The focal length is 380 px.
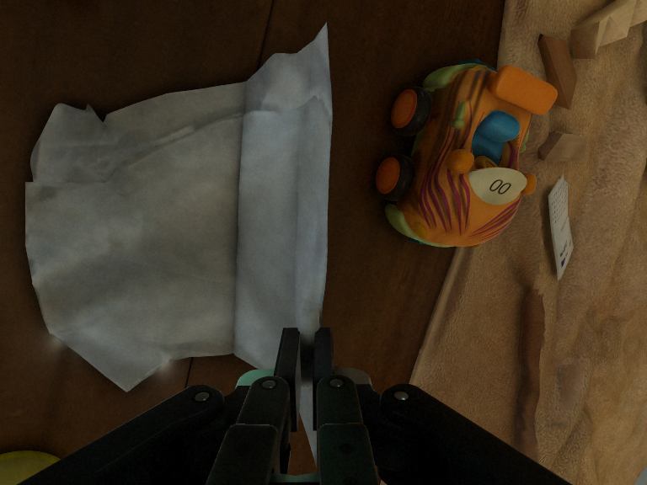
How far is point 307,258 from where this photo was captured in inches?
6.78

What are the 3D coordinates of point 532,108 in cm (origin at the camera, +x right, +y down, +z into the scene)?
(12.6, -8.1, 22.9)

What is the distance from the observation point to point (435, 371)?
1.086ft

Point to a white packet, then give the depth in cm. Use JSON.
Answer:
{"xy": [558, 221], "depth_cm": 31.6}

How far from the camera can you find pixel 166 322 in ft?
0.709

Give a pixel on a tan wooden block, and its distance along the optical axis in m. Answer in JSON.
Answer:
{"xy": [548, 151], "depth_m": 0.290}

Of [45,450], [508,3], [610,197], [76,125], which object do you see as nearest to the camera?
[76,125]

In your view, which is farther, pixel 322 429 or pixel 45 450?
pixel 45 450

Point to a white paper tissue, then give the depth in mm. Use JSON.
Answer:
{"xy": [113, 268], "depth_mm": 198}

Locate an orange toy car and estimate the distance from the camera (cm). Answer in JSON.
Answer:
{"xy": [494, 118], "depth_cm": 22.7}

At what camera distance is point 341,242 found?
26.6 centimetres

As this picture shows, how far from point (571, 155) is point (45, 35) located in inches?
13.93

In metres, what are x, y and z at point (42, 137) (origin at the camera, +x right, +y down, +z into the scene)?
(-0.129, -0.048, 0.174)

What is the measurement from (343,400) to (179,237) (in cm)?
14.0

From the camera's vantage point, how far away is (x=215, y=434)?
10.5 cm

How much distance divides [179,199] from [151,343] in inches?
3.30

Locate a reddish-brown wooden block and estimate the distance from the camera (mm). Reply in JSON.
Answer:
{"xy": [549, 50], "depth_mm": 278}

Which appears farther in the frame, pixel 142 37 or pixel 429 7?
pixel 429 7

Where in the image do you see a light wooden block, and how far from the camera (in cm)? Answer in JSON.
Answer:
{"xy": [601, 29], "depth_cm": 28.2}

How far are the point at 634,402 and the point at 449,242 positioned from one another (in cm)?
47.1

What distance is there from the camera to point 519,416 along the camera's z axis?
1.280 ft

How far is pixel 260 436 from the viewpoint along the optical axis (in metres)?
0.088

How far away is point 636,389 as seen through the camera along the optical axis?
1.664ft
